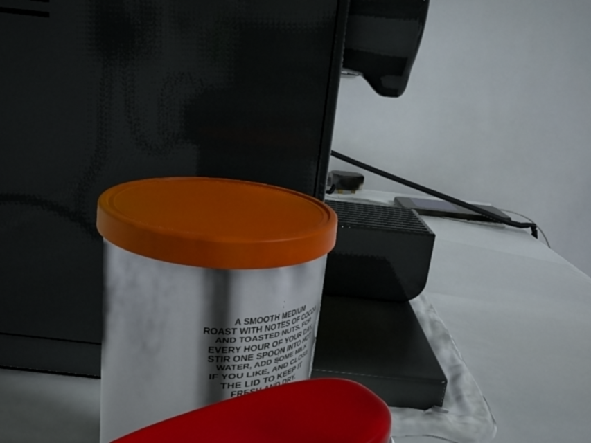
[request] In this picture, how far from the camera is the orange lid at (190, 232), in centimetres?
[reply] 14.7 cm
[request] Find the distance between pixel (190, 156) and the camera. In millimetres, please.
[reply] 264 mm
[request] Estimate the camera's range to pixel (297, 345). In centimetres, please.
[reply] 16.8 cm
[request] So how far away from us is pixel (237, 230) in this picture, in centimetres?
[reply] 15.4 cm
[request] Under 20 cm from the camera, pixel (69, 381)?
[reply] no
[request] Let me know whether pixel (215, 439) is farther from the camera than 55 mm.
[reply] yes
